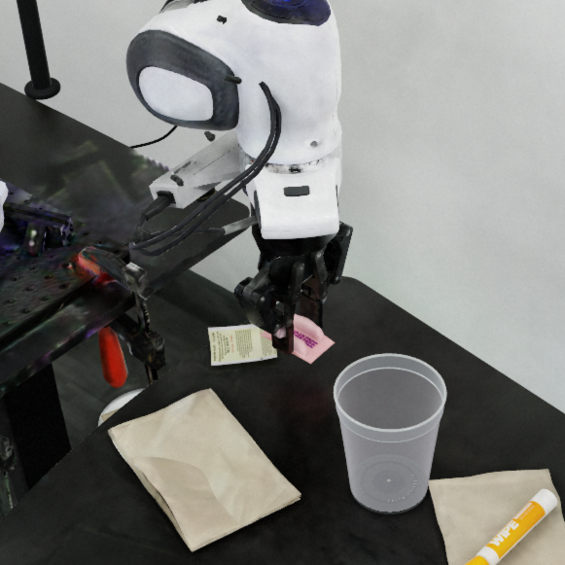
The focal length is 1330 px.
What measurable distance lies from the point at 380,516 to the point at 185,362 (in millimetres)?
271

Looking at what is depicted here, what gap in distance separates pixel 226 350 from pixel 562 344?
3.295 ft

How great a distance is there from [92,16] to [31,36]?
2.911ft

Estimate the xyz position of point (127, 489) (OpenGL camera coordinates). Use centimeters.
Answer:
(-13.6, -18.2, -116.2)

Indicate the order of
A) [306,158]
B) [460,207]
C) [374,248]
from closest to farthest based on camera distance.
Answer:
[306,158] < [460,207] < [374,248]

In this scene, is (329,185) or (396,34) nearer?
(329,185)

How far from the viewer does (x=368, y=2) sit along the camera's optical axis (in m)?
2.051

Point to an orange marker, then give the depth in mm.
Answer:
(524, 521), 1090 mm

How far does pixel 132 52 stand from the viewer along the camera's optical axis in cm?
108.1

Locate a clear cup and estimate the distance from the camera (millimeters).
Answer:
(380, 456), 1073 millimeters

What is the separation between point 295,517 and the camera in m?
1.129

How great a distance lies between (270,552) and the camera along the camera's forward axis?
110.0 centimetres

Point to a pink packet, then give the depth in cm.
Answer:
[311,334], 125.1 cm

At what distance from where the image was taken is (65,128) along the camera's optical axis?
1672mm

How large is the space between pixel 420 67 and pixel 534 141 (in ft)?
0.708

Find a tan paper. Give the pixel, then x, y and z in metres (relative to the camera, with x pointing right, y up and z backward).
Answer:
[160,473], at (-0.107, -0.168, -1.165)

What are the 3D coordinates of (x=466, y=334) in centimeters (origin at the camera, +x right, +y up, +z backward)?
(31.9, -9.0, -230.5)

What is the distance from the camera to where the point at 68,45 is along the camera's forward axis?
8.713 feet

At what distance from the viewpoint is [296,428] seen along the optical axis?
3.978ft

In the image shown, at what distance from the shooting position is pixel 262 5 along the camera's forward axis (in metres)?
1.015

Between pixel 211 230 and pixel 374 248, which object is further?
pixel 374 248
